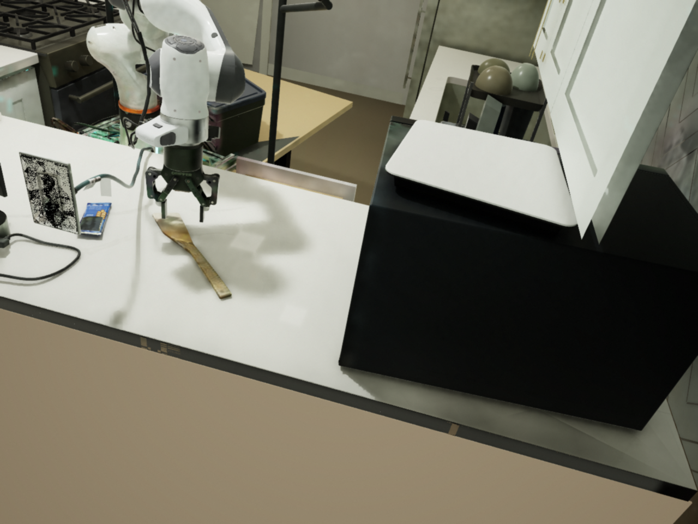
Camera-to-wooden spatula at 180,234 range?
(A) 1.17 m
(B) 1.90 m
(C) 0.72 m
A

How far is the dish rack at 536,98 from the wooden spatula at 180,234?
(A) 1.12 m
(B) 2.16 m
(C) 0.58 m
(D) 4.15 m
A

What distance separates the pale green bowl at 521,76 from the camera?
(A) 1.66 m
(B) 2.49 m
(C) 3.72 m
A

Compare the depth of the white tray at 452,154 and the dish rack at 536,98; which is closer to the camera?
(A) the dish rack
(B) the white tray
B

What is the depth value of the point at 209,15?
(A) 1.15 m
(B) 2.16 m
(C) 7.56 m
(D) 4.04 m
A

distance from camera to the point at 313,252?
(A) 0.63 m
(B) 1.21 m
B

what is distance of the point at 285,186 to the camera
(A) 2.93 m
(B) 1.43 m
B

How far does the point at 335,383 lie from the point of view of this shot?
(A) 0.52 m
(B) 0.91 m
B

